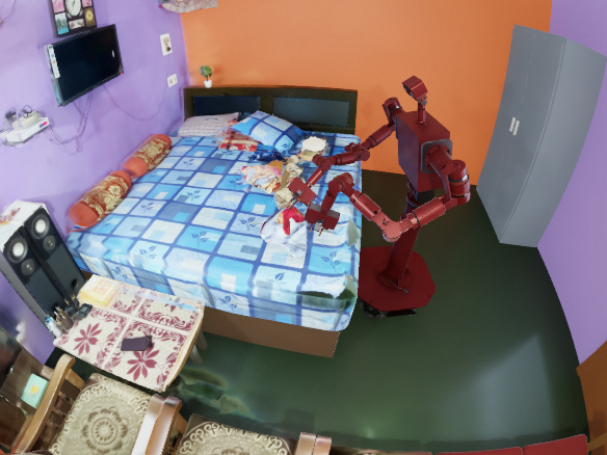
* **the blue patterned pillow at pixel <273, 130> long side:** 1.7 ft
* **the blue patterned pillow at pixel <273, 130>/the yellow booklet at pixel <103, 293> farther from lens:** the blue patterned pillow
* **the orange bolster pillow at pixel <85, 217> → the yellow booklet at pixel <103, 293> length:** 1.8 ft
